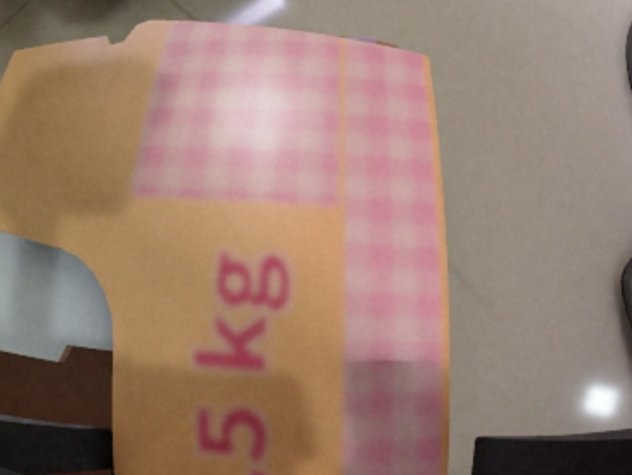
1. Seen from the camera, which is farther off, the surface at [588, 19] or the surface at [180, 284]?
surface at [588, 19]
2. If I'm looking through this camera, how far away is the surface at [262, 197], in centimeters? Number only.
9.3
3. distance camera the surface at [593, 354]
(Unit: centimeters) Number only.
16.4
